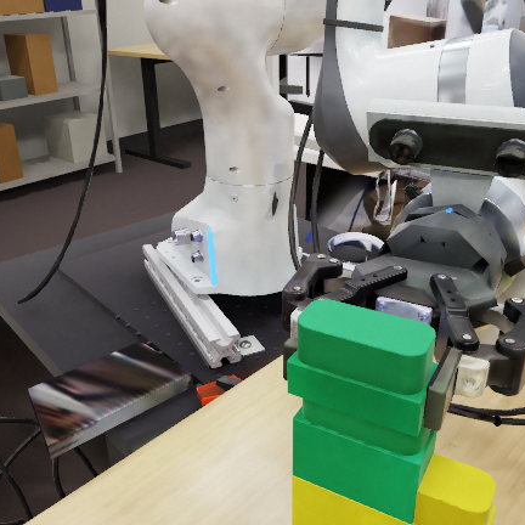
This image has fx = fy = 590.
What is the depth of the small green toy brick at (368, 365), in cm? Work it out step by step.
Real size: about 5.9 cm
Edge pixels: (298, 347), (428, 382)
Apparent size = sqrt((428 - 298)^2 + (382 - 347)^2) = 135 px
Depth = focal length * real size / apparent size = 590 * 5.9 / 135 = 25.8 cm
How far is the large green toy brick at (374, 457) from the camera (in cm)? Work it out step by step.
Real size: about 6.4 cm
Edge pixels: (292, 433), (425, 472)
Apparent size = sqrt((425 - 292)^2 + (472 - 433)^2) = 139 px
Depth = focal length * real size / apparent size = 590 * 6.4 / 139 = 27.2 cm
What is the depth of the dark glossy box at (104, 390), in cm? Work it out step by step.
Real size: about 16.5 cm
Edge pixels: (38, 424), (168, 359)
Apparent size = sqrt((168 - 38)^2 + (424 - 359)^2) = 145 px
Depth = focal length * real size / apparent size = 590 * 16.5 / 145 = 67.1 cm
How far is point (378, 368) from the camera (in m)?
0.254
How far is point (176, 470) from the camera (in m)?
0.468
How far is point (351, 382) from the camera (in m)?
0.263
